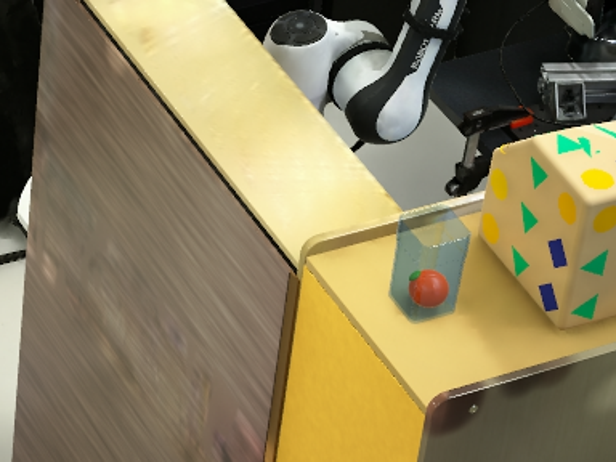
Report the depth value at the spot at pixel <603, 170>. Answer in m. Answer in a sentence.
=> It's about 3.3 meters away.
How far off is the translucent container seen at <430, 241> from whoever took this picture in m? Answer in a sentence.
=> It's roughly 3.4 meters from the lens.
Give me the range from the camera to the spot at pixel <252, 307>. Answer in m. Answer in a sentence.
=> Its depth is about 3.6 meters.
